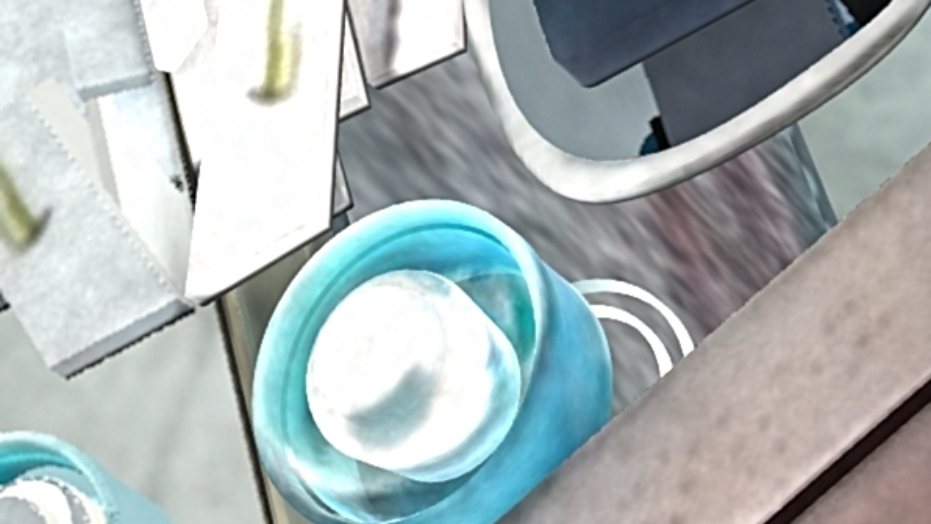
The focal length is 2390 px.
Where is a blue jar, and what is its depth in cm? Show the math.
Location: (422, 421)
Endpoints: (281, 496), (546, 264)
Size in the image = √((546 - 281)² + (496 - 264)²) = 352 px
True size ≈ 9.8 cm
Distance = focal length · true size / size in the image = 2390 · 9.8 / 352 = 66.5 cm
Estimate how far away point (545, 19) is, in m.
0.68
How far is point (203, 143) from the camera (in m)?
0.76
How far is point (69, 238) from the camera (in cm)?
69.3
